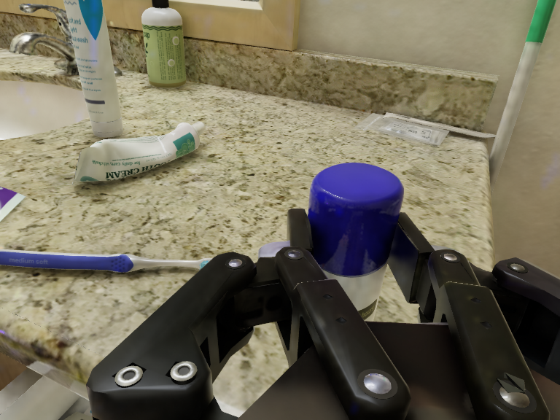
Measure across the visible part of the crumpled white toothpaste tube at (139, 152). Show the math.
Physical size ≈ 13.7 cm
Opposite edges: (76, 166), (199, 140)
Size in pixels = sqrt((199 - 76)^2 + (166 - 140)^2) = 126 px
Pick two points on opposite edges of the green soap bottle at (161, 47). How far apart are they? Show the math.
Physical size ≈ 6.5 cm
Opposite edges: (145, 49), (183, 45)
Size in pixels = sqrt((183 - 145)^2 + (49 - 45)^2) = 38 px
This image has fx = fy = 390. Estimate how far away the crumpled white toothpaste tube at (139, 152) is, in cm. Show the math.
Depth = focal length * physical size / size in pixels = 390 * 13.7 / 126 = 42.4 cm
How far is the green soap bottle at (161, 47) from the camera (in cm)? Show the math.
Depth = focal length * physical size / size in pixels = 390 * 6.5 / 38 = 66.7 cm
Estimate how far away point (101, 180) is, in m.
0.382
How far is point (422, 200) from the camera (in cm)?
39.6
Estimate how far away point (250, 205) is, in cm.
37.1
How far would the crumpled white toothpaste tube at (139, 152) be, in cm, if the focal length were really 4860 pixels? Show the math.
Depth = focal length * physical size / size in pixels = 4860 * 13.7 / 126 = 528.4 cm
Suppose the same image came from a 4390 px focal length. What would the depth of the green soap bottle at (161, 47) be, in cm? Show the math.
Depth = focal length * physical size / size in pixels = 4390 * 6.5 / 38 = 750.9 cm
